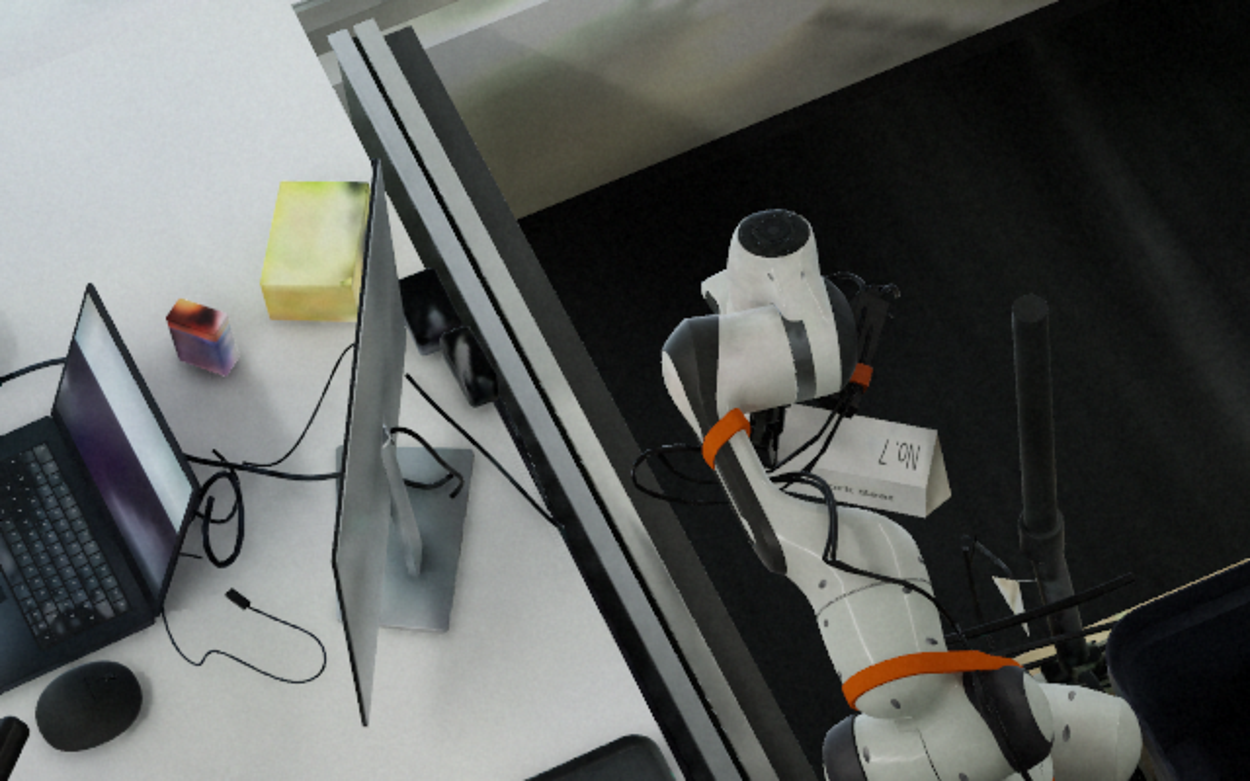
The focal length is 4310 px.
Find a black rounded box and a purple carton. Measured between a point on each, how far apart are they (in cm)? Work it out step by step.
Black rounded box: at (477, 373), depth: about 507.7 cm
Purple carton: at (209, 352), depth: about 514.6 cm
Difference across the image: about 32.3 cm
Depth difference = 514.6 - 507.7 = 6.9 cm
Straight-line distance = sqrt(difference across the image^2 + depth difference^2) = sqrt(32.3^2 + 6.9^2) = 33.0 cm
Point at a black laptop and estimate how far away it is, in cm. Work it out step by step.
Location: (92, 510)
Edge pixels: (100, 296), (100, 647)
Size in the image = 647 - 296 = 351 px
Physical size: about 40.5 cm
Depth = focal length * physical size / size in the image = 4310 * 40.5 / 351 = 497.3 cm
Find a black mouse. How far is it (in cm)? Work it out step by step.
Location: (106, 703)
Edge pixels: (39, 730), (138, 680)
Size in the image = sqrt((138 - 39)^2 + (730 - 680)^2) = 111 px
Physical size: about 12.4 cm
Depth = focal length * physical size / size in the image = 4310 * 12.4 / 111 = 481.5 cm
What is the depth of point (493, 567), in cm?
497.6
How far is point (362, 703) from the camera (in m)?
4.71
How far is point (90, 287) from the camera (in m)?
5.01
